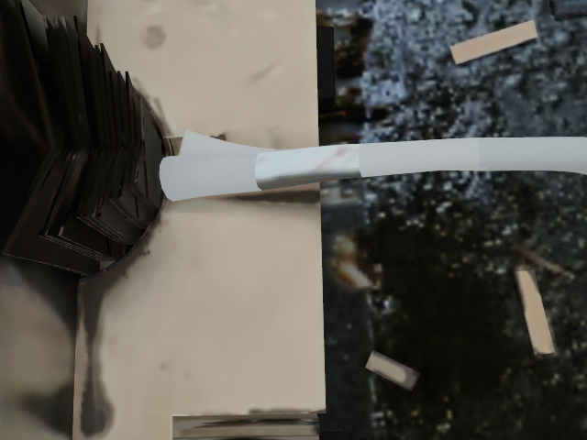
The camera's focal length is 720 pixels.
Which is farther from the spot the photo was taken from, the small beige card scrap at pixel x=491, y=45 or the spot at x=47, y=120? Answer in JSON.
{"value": "small beige card scrap at pixel x=491, y=45"}

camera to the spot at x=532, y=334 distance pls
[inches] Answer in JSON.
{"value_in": 25.4}

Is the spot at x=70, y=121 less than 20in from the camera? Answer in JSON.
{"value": true}

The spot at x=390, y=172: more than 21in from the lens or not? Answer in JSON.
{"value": false}

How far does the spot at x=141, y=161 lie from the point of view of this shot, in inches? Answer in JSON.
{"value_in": 10.0}

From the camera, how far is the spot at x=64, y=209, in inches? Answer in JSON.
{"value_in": 9.1}

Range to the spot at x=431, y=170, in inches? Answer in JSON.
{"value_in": 9.7}

